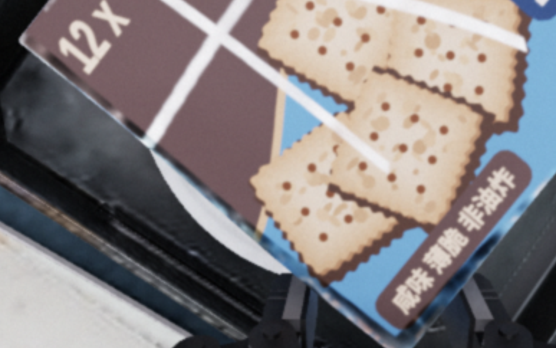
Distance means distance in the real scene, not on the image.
distance between pixel (216, 66) and pixel (76, 347): 0.167 m
lens-to-pixel (76, 347) distance: 0.234 m
pixel (112, 338) distance from viewpoint: 0.233 m
pixel (6, 124) or pixel (216, 66) farther away: pixel (6, 124)
pixel (43, 266) observed depth: 0.241 m
pixel (473, 286) depth estimate: 0.135 m
